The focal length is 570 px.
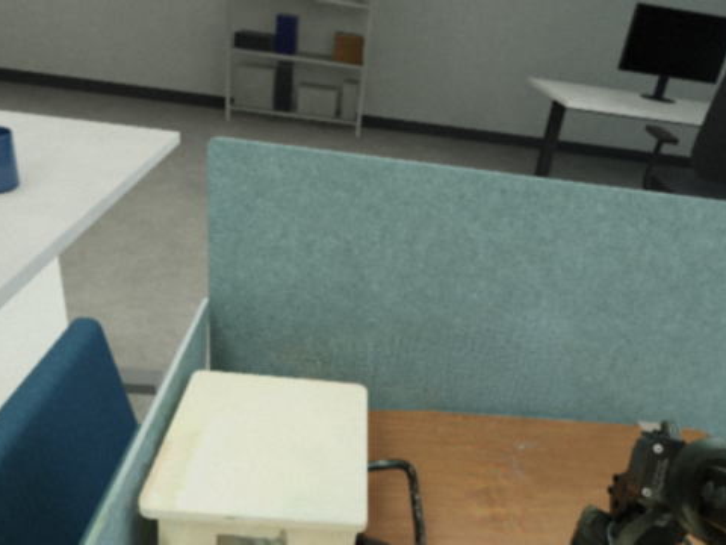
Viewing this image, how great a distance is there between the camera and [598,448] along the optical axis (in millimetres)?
638

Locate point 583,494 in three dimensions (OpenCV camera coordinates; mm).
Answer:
(228, 229, 576)

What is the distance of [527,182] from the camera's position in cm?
54.7

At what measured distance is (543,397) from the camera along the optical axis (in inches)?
26.35

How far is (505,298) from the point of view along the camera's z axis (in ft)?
1.99

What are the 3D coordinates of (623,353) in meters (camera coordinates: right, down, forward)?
(0.302, 0.094, 0.641)

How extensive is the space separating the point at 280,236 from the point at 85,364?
35.7 cm

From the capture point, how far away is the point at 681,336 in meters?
0.63

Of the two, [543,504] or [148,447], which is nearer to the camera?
[148,447]

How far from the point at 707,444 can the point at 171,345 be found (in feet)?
5.86

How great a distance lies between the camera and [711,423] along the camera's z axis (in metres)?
0.69

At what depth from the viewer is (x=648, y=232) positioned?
57.1 cm

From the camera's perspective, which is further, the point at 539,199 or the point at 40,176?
the point at 40,176

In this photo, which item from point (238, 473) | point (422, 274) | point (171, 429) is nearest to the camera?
point (238, 473)

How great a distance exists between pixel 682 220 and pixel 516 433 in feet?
0.97

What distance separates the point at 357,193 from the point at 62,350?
17.21 inches

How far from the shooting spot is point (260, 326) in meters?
0.62
